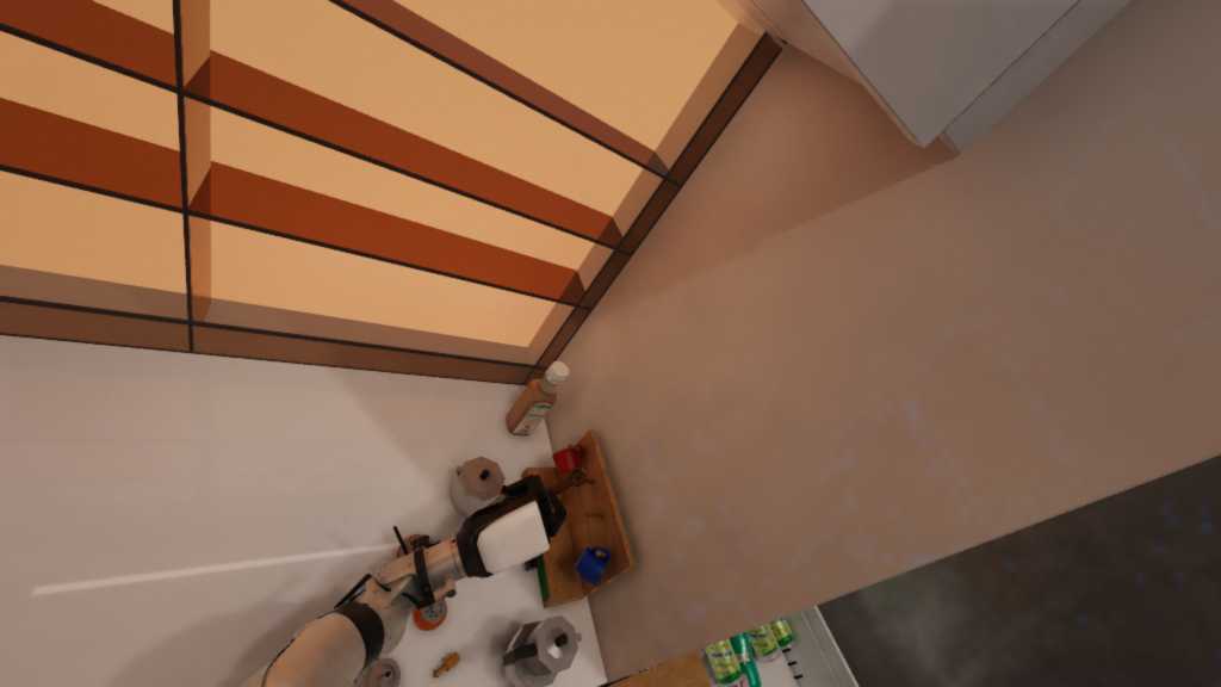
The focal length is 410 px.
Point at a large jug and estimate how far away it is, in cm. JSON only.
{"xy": [469, 493], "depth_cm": 67.0}
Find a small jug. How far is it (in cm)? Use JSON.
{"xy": [541, 645], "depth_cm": 53.7}
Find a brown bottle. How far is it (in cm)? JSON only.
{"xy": [516, 418], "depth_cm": 84.5}
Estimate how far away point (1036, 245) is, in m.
0.339
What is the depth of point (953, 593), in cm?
103.4
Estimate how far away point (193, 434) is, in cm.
58.4
